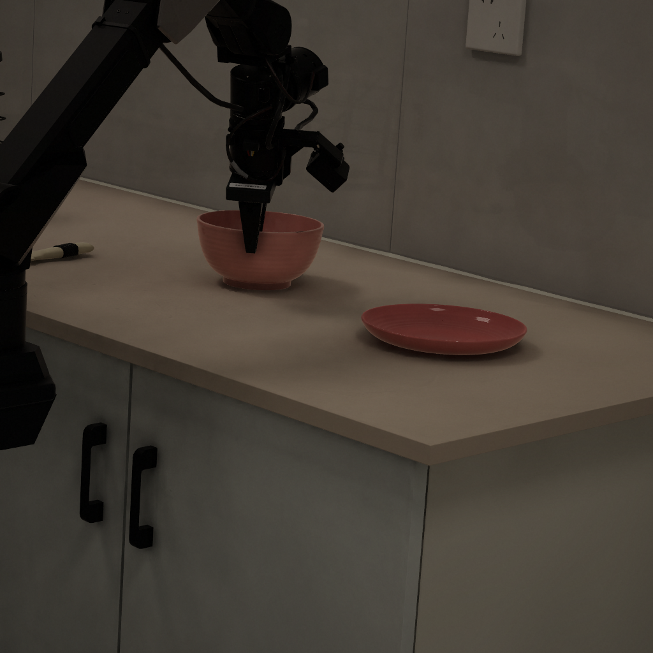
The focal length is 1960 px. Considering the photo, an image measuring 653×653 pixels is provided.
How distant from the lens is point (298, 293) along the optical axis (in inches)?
88.94

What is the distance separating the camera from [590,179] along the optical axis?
228.2cm

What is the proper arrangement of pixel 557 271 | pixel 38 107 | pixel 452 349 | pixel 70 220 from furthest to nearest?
1. pixel 70 220
2. pixel 557 271
3. pixel 452 349
4. pixel 38 107

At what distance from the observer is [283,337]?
203.9 centimetres

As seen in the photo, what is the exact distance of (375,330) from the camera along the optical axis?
6.581ft

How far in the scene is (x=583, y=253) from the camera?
2.300 m

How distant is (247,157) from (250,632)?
53.5 cm

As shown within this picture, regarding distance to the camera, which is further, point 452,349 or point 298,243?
point 298,243

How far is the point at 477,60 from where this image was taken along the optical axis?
93.96 inches

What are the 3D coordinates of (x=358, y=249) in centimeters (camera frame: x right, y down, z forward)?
(4.1, -10.0, 255.8)

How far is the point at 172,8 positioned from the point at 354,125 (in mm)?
679

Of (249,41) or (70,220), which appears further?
(70,220)

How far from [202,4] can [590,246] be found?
602mm

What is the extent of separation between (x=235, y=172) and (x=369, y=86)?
0.424 m

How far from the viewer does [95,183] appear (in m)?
2.951

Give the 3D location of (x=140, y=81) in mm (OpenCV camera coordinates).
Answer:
(-271, -356, 2854)

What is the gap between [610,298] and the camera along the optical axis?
2279 millimetres

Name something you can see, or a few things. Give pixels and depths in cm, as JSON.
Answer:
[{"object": "pink plate", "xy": [402, 329], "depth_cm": 208.8}, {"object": "white knife", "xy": [51, 252], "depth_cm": 234.6}, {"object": "pink bowl", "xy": [282, 254], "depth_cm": 222.1}]
